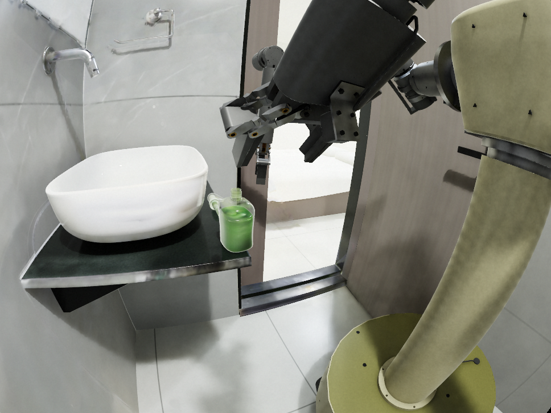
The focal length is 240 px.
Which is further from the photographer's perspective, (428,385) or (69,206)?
(428,385)

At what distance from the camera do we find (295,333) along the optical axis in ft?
3.48

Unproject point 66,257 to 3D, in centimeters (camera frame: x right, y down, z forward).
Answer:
(-39.0, 9.7, 31.6)

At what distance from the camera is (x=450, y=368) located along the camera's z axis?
32.3cm

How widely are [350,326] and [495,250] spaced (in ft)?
3.35

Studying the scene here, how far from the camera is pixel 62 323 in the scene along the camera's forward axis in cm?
33.5

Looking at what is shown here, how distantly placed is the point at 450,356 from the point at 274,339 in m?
0.85

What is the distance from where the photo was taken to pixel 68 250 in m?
0.34

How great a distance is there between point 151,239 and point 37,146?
1.130 feet

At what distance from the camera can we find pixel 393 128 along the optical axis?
958 millimetres

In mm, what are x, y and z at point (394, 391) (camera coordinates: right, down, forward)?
(303, 469, 420)

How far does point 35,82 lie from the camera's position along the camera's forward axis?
10.28 inches

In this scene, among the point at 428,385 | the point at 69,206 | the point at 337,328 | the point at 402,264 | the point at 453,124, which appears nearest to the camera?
the point at 69,206

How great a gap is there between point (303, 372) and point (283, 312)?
385 mm

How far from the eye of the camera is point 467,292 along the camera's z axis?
0.29 meters

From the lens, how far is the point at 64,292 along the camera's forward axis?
13.49 inches

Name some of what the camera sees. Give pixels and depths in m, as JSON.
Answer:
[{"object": "white vessel sink", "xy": [124, 182], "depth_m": 0.607}, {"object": "chrome wall tap", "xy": [85, 52], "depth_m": 0.322}, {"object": "green soap bottle", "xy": [240, 238], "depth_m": 0.397}, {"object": "towel holder", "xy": [151, 17], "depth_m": 0.524}]
